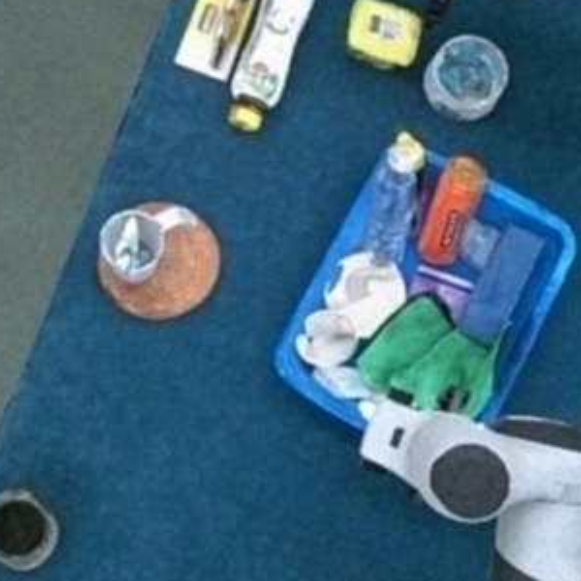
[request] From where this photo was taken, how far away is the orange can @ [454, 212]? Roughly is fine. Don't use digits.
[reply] One hundred seventy-seven centimetres.
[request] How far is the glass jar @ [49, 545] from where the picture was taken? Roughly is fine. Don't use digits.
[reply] One hundred sixty-eight centimetres.
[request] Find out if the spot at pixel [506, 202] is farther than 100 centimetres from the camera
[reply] Yes.
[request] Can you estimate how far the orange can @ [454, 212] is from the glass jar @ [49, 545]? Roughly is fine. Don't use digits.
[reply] Sixty-five centimetres.
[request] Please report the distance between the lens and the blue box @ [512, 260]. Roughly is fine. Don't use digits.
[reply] One hundred eighty centimetres.
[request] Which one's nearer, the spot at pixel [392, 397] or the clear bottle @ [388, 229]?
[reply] The spot at pixel [392, 397].
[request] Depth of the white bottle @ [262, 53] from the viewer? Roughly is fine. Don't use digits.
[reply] One hundred eighty-three centimetres.
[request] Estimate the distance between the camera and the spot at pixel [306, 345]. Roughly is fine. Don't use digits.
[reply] One hundred eighty centimetres.
